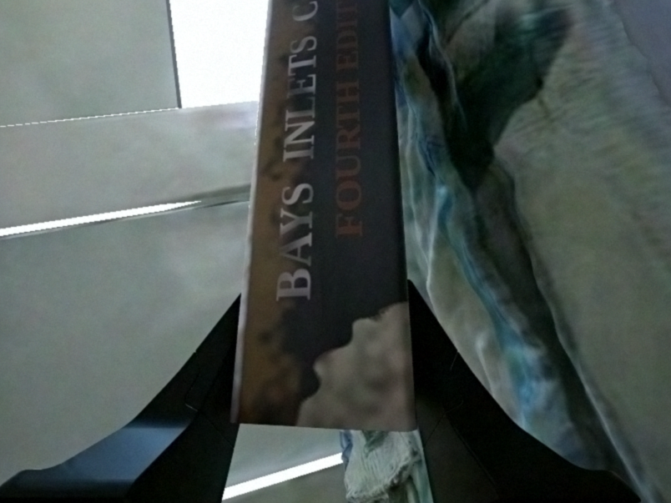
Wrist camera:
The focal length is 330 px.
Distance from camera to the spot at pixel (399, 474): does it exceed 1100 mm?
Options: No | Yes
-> No
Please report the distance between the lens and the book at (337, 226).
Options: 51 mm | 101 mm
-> 101 mm
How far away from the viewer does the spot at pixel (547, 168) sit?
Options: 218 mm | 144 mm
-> 144 mm
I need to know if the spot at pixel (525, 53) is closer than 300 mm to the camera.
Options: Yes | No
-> Yes
